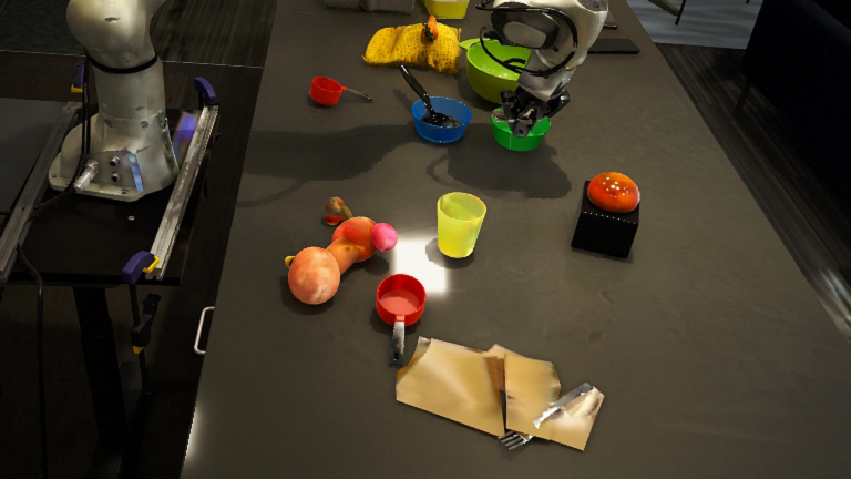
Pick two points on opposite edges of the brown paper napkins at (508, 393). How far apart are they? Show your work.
Physical span ≈ 25.6 cm
Opposite edges: (410, 360), (593, 422)
Apparent span = √((593 - 410)² + (422 - 360)²) = 193 px
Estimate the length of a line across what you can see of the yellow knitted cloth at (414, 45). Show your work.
Physical span ≈ 21.5 cm
Opposite edges: (369, 41), (460, 50)
Apparent span = √((460 - 369)² + (50 - 41)²) = 91 px
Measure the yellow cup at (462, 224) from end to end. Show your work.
Physical span ≈ 10.3 cm
Opposite edges: (462, 192), (462, 256)
Apparent span = 256 - 192 = 64 px
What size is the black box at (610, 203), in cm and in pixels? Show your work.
Physical span ≈ 13.6 cm
Opposite edges: (599, 253), (617, 173)
Apparent span = √((617 - 599)² + (253 - 173)²) = 82 px
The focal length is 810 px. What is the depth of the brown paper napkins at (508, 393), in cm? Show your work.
Depth = focal length × physical span / apparent span = 810 × 25.6 / 193 = 107.4 cm
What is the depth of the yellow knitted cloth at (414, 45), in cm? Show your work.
Depth = focal length × physical span / apparent span = 810 × 21.5 / 91 = 191.4 cm
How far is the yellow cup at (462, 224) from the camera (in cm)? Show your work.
Depth = focal length × physical span / apparent span = 810 × 10.3 / 64 = 130.4 cm
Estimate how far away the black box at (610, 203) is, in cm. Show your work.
Depth = focal length × physical span / apparent span = 810 × 13.6 / 82 = 134.3 cm
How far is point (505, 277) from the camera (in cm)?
127.8
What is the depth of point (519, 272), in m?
1.29
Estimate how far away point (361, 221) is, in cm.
124.5
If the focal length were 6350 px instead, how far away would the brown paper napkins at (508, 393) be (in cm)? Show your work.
Depth = focal length × physical span / apparent span = 6350 × 25.6 / 193 = 842.3 cm
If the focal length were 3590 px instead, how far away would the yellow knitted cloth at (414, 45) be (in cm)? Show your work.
Depth = focal length × physical span / apparent span = 3590 × 21.5 / 91 = 848.2 cm
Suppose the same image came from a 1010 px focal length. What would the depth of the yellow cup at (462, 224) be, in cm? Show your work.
Depth = focal length × physical span / apparent span = 1010 × 10.3 / 64 = 162.5 cm
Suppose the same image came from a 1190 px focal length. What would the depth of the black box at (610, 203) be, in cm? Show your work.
Depth = focal length × physical span / apparent span = 1190 × 13.6 / 82 = 197.4 cm
